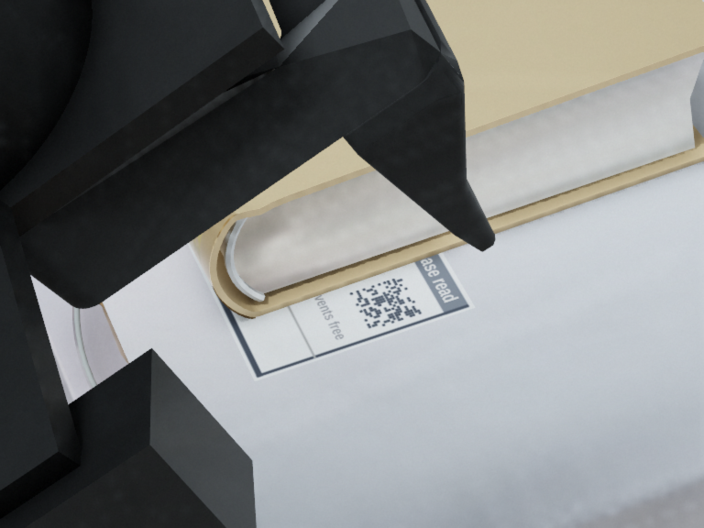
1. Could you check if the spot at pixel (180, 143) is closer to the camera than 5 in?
No.
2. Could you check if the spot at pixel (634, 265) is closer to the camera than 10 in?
No.
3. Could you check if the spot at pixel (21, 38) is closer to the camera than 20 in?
Yes.
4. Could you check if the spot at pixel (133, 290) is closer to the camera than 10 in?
No.
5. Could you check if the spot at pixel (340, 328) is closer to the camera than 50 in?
Yes.
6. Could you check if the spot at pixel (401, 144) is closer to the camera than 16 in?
Yes.
